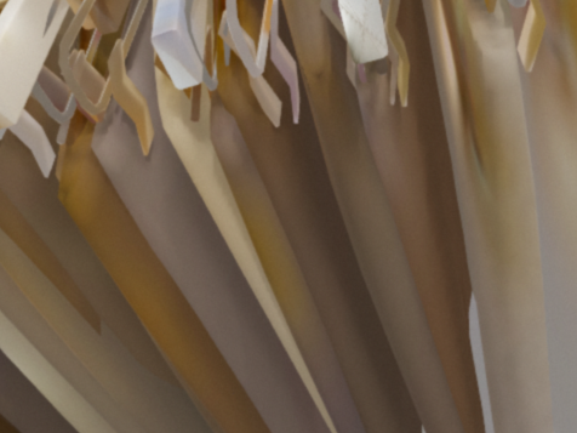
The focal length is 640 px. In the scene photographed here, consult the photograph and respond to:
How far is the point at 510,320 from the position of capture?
0.951 ft

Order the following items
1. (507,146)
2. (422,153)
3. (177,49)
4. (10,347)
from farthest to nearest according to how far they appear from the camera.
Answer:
(10,347) → (422,153) → (507,146) → (177,49)

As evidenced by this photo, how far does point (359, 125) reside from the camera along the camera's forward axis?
23.4cm

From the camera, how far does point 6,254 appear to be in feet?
0.864

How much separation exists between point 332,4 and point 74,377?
0.833 ft

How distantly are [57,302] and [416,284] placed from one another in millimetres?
166

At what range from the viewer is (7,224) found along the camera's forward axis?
0.260 metres

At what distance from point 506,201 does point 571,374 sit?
0.157 metres

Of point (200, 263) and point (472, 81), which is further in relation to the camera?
point (200, 263)

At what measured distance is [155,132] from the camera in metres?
0.278

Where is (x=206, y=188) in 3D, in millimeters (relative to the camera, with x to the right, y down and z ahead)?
(-32, -11, 246)

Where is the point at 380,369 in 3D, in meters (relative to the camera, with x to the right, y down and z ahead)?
(0.050, 0.085, 0.374)

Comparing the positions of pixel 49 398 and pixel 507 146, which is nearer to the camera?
pixel 507 146

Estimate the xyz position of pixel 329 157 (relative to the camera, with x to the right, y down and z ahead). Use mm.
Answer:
(14, -22, 236)

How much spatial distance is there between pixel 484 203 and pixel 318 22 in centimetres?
9.8

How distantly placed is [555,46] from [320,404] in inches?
8.54

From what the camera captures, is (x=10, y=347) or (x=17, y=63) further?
(x=10, y=347)

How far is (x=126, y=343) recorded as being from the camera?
338 mm

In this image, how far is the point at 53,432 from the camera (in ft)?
1.381

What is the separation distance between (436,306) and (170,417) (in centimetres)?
16.9

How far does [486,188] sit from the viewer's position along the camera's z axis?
0.249m

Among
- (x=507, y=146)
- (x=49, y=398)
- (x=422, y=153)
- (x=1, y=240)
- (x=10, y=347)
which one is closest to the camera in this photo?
(x=507, y=146)

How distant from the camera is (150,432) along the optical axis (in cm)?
36.5
